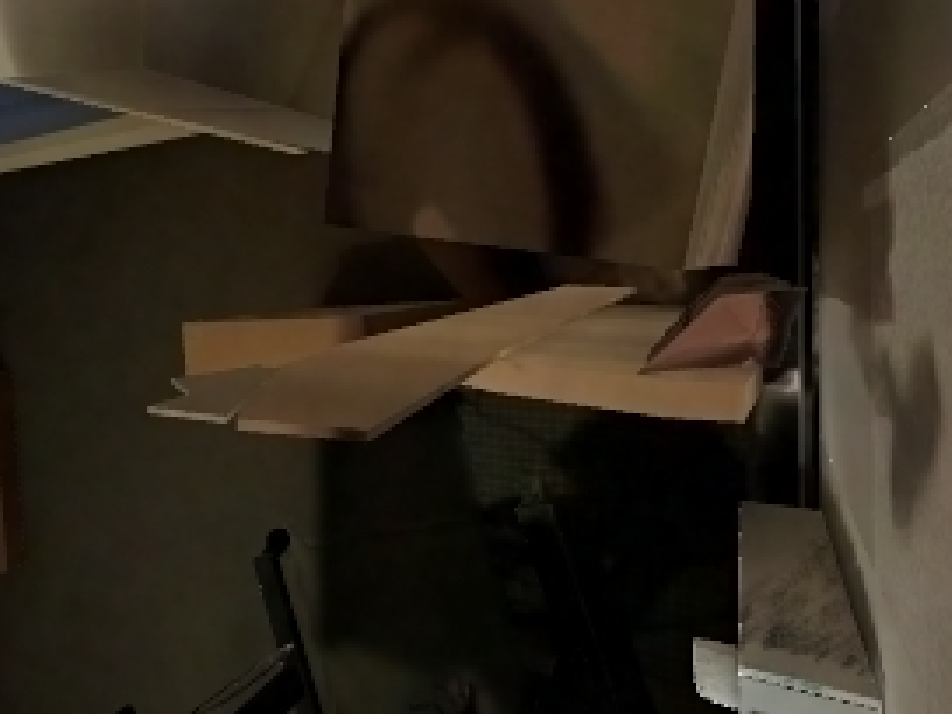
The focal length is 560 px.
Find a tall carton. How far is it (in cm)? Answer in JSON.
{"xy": [568, 145], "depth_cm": 23.6}
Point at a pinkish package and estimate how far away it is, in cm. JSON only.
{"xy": [729, 320], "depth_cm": 43.9}
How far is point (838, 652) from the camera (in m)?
0.595
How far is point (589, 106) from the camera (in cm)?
23.2
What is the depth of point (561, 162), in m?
0.238
